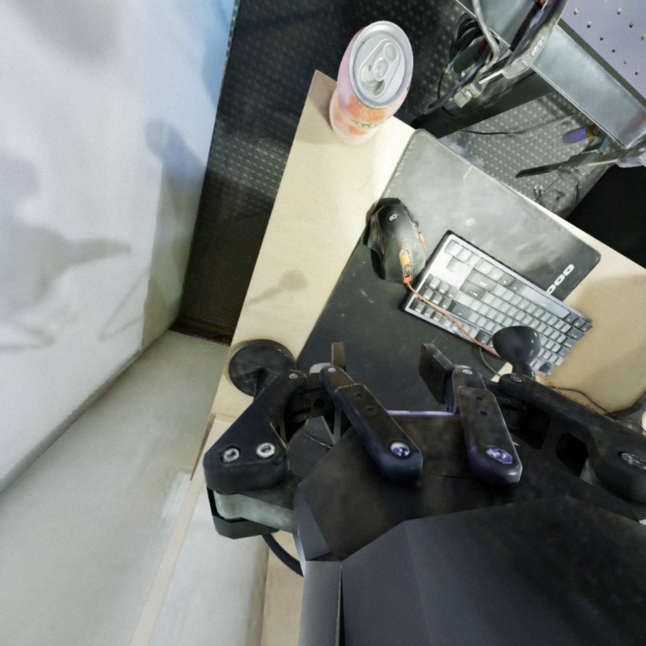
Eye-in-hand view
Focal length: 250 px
<question>So how far away from us is the point at (638, 12) in this picture?</question>
<answer>Approx. 31.0 cm</answer>
<question>So which is further, the pink drink can at (380, 50) or the black computer mouse at (397, 237)?</question>
<answer>The black computer mouse</answer>
<question>Is it the point at (470, 58) or the point at (257, 250) that's closer to the camera?</question>
<answer>The point at (470, 58)</answer>
